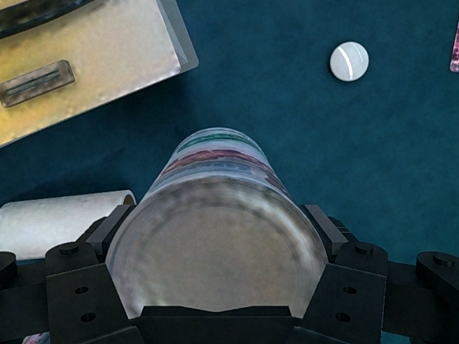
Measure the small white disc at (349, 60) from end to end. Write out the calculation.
True size ≈ 3.0 cm
Edges: (349, 41), (349, 80)
Apparent size = 80 - 41 = 39 px
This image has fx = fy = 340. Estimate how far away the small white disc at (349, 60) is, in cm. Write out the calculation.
Distance = focal length · true size / apparent size = 340 · 3.0 / 39 = 26.2 cm
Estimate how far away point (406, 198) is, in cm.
28.5
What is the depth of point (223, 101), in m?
0.27
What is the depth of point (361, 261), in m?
0.09
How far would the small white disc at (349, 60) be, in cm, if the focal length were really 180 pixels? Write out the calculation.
Distance = focal length · true size / apparent size = 180 · 3.0 / 39 = 13.8 cm
